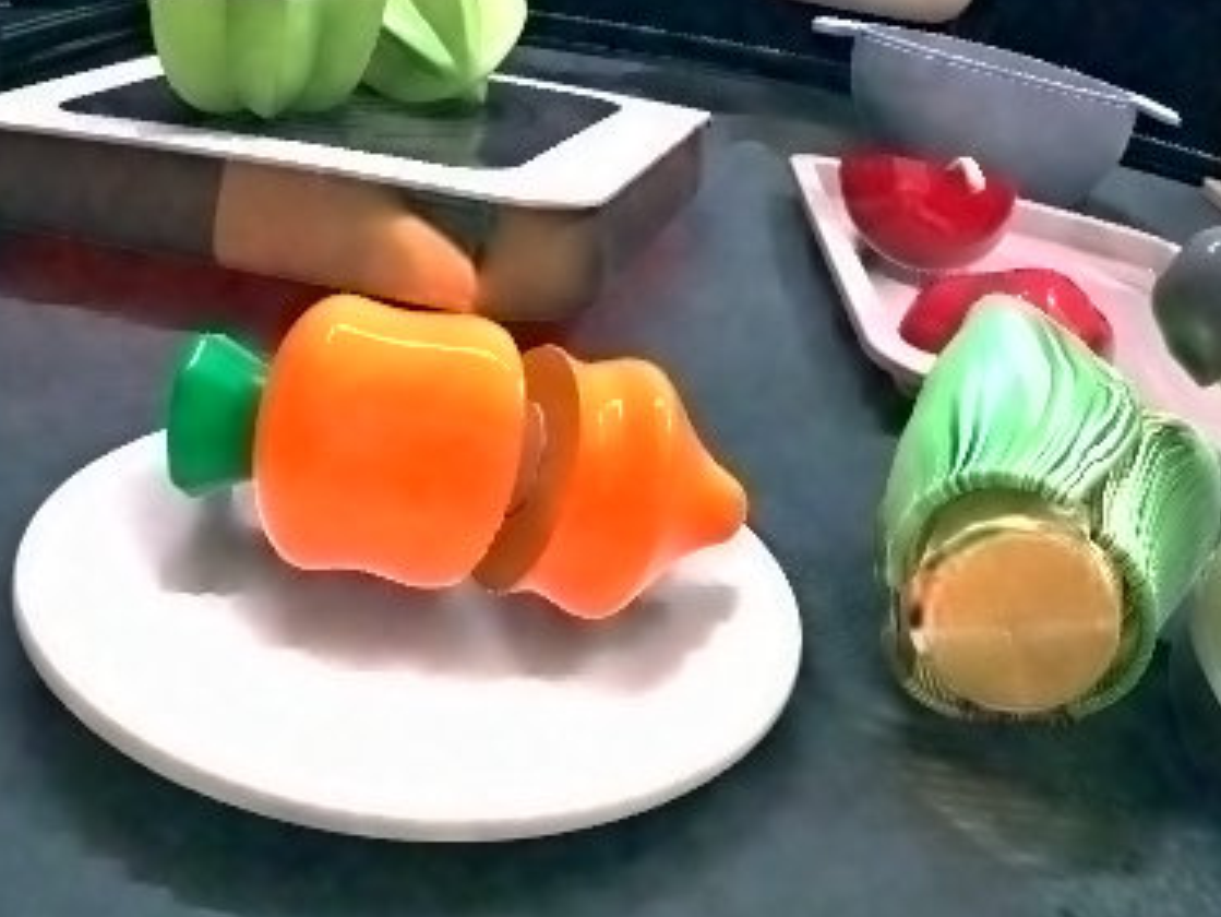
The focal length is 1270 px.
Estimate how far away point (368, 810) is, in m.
0.117
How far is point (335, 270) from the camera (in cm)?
24.2
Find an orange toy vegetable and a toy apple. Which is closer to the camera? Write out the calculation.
Orange toy vegetable: at (384, 437), depth: about 14.7 cm
Toy apple: at (888, 211), depth: about 32.5 cm
Depths: 14.7 < 32.5
Answer: orange toy vegetable
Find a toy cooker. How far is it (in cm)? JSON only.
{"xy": [40, 162], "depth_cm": 25.2}
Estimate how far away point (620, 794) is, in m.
0.124
